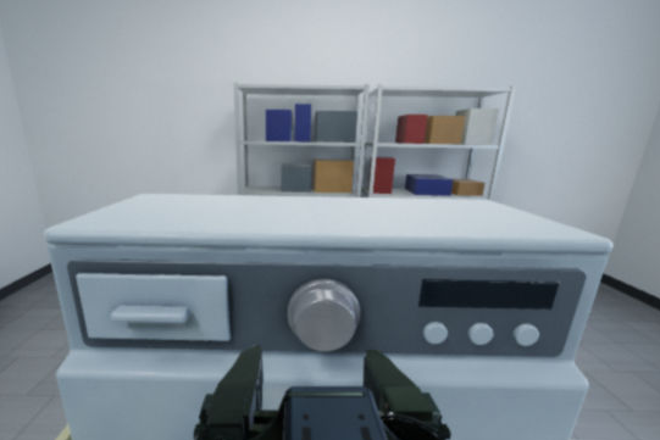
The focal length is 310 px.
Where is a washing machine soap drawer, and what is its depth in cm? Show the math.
Position in the image: (203, 310)
Edge pixels: (81, 305), (228, 308)
Apparent size = √((228 - 81)² + (308 - 305)²) = 147 px
Real size ≈ 10.0 cm
Depth = focal length × real size / apparent size = 310 × 10.0 / 147 = 21.1 cm
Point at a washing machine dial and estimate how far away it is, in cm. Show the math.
Position in the image: (325, 312)
Edge pixels: (323, 279), (323, 351)
Apparent size = 351 - 279 = 72 px
Real size ≈ 4.7 cm
Depth = focal length × real size / apparent size = 310 × 4.7 / 72 = 20.2 cm
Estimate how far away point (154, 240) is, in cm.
20.3
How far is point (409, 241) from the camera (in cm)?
20.2
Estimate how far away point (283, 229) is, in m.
0.214
